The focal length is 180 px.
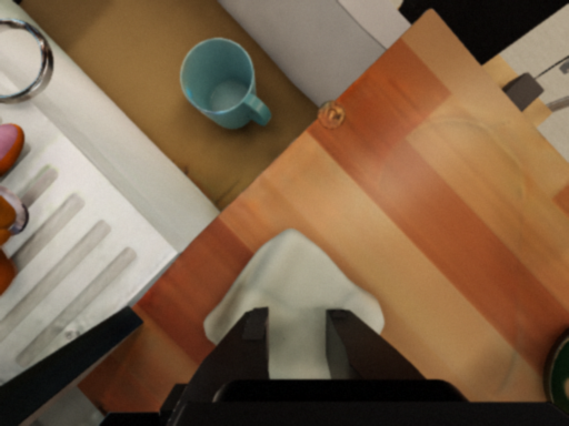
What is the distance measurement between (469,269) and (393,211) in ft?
0.151

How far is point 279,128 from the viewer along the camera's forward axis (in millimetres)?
182

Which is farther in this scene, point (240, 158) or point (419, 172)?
point (240, 158)

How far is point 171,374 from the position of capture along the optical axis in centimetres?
8.9

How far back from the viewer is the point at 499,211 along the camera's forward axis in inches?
3.30

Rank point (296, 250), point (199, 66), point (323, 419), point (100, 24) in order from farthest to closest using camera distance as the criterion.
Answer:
point (100, 24) > point (199, 66) > point (296, 250) > point (323, 419)

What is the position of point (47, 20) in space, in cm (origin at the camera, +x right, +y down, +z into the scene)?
(-24.2, -19.7, 18.0)

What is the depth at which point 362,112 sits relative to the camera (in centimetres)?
8.3

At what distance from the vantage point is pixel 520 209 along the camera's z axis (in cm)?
8.4

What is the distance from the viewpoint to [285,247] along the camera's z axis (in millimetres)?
75

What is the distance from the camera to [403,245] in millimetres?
85

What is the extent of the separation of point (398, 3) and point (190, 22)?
793 millimetres

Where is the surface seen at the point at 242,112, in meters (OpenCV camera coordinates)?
(-0.036, -0.087, 0.153)

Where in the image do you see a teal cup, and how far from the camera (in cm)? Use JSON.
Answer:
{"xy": [229, 80], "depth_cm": 17.6}

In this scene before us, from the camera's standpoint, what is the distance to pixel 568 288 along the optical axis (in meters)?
0.085

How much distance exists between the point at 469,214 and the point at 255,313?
0.354 feet

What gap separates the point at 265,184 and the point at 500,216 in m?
0.113
